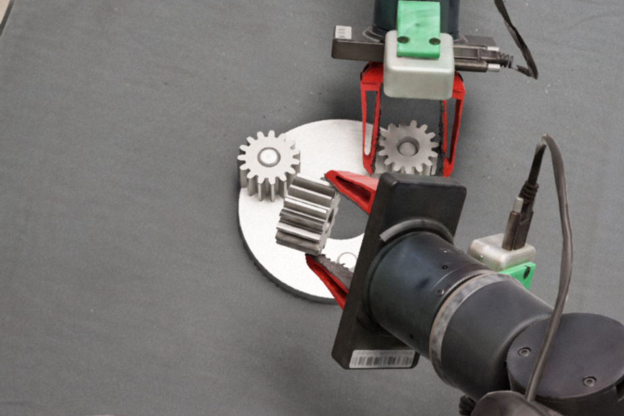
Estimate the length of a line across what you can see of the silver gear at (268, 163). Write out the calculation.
Actual size ≈ 4.4 cm
Endpoints: (267, 136), (271, 202)
Size in the image = √((271 − 267)² + (202 − 136)²) = 66 px
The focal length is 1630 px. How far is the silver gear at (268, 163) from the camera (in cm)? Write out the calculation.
Distance from the camera = focal length × actual size / size in the image = 1630 × 4.4 / 66 = 108.7 cm
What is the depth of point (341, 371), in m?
1.056
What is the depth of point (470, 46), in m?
1.019
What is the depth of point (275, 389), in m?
1.047
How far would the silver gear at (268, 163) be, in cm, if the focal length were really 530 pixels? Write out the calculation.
Distance from the camera = focal length × actual size / size in the image = 530 × 4.4 / 66 = 35.3 cm
